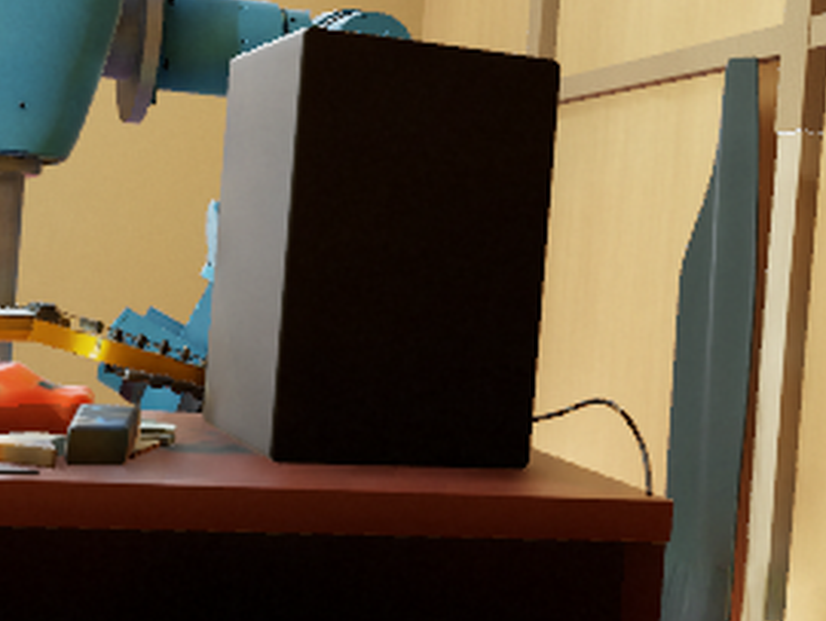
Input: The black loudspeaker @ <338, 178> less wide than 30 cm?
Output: yes
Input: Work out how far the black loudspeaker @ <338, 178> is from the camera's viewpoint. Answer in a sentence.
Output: The distance between the camera and the black loudspeaker @ <338, 178> comes out to 80.0 cm.
